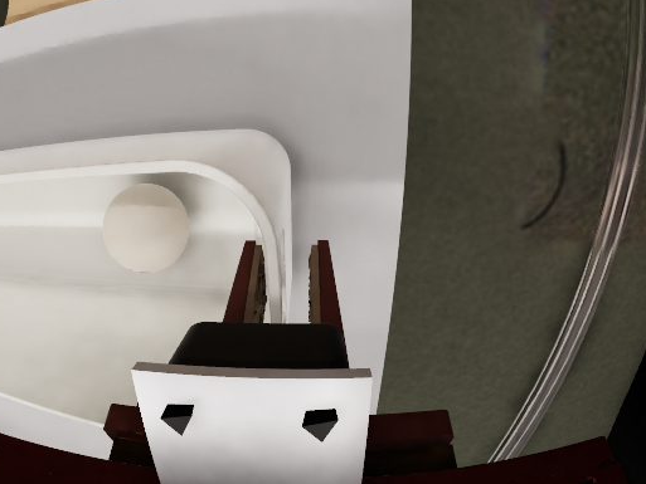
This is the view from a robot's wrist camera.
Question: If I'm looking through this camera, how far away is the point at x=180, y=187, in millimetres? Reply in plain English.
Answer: From the lens, the point at x=180, y=187 is about 180mm away.

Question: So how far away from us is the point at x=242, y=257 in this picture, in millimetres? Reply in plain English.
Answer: From the look of it, the point at x=242, y=257 is 123mm from the camera.

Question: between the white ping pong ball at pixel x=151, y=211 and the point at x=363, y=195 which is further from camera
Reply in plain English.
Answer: Measured from the camera, the farther of the white ping pong ball at pixel x=151, y=211 and the point at x=363, y=195 is the point at x=363, y=195.

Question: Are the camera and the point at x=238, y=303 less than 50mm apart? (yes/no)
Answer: No

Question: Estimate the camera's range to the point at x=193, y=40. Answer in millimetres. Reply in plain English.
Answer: Looking through the camera, the point at x=193, y=40 is about 155mm away.

